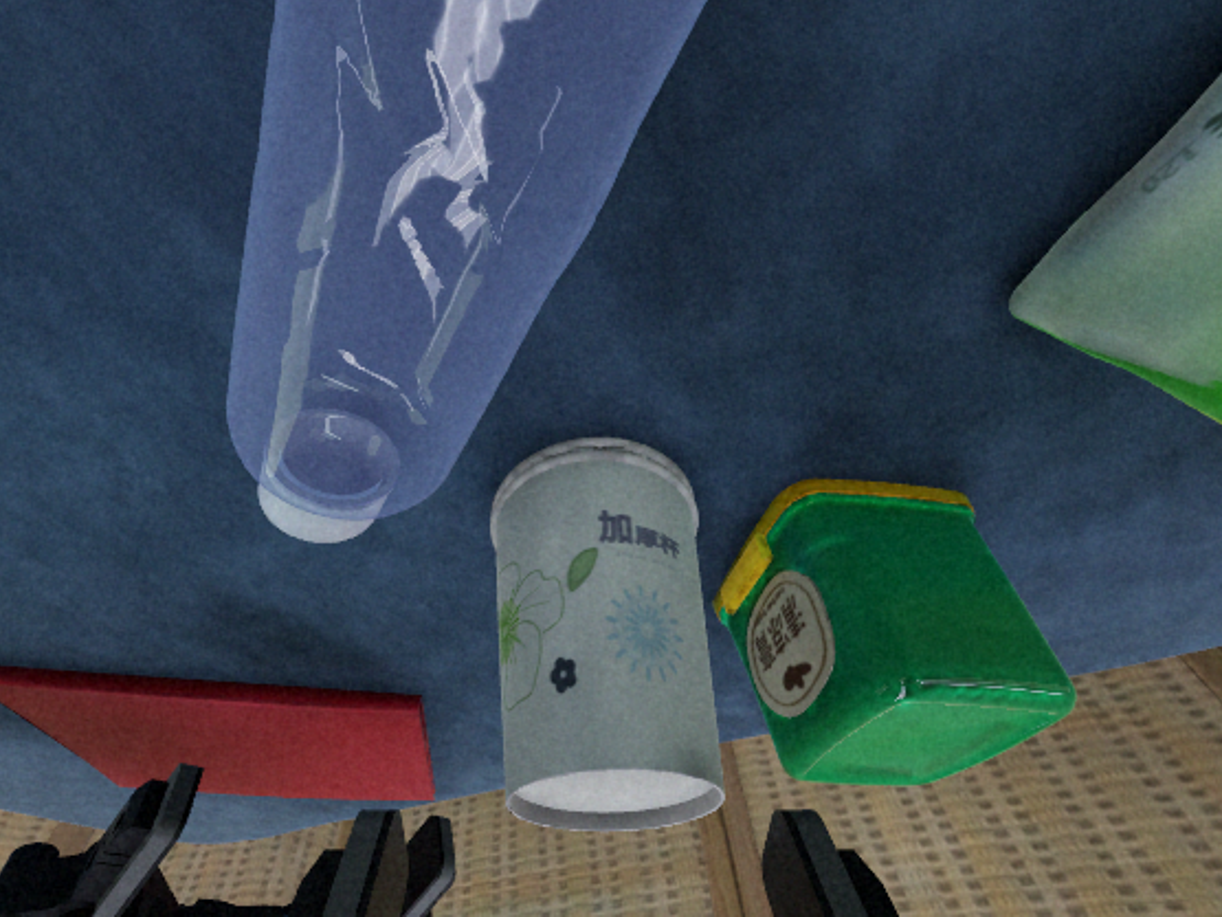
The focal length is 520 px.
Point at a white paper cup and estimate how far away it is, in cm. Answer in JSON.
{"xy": [651, 746], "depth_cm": 11.1}
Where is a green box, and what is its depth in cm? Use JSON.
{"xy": [941, 669], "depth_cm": 13.5}
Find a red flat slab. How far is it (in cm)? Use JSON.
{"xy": [293, 746], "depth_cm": 33.2}
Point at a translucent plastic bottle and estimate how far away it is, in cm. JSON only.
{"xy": [376, 326], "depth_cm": 8.0}
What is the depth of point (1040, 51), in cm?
10.1
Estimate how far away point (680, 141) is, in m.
0.111
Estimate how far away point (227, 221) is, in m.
0.122
